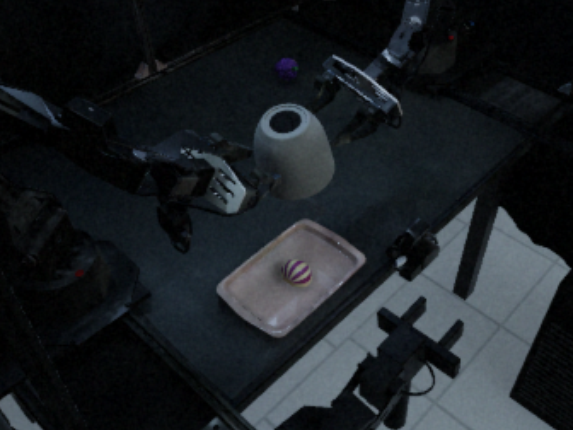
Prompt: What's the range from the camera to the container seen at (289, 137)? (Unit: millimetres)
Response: Its depth is about 898 mm.

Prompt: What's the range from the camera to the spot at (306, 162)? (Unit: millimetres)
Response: Its depth is about 919 mm.

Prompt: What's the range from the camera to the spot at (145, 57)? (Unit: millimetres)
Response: Its depth is about 1406 mm.

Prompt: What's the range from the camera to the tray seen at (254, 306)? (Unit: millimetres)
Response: Its depth is about 987 mm.

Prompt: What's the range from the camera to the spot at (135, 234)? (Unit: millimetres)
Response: Its depth is about 1109 mm.

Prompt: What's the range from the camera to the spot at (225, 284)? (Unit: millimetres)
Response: Its depth is about 1013 mm.

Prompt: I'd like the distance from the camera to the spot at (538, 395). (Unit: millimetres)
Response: The depth is 1572 mm.

